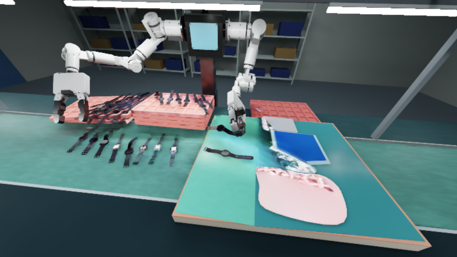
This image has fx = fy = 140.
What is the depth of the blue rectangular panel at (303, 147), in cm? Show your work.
True size ≈ 22.7 cm
Edges: (276, 144), (320, 149)
Size in pixels = √((320 - 276)² + (149 - 144)²) = 44 px
Distance from the camera = focal length × true size / size in pixels = 140 × 22.7 / 44 = 72.2 cm
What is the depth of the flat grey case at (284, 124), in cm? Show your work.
True size ≈ 18.8 cm
Edges: (266, 122), (295, 126)
Size in pixels = √((295 - 266)² + (126 - 122)²) = 29 px
Distance from the camera = focal length × true size / size in pixels = 140 × 18.8 / 29 = 90.8 cm
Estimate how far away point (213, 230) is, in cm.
49.2
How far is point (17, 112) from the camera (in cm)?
107.2
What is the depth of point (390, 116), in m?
0.828
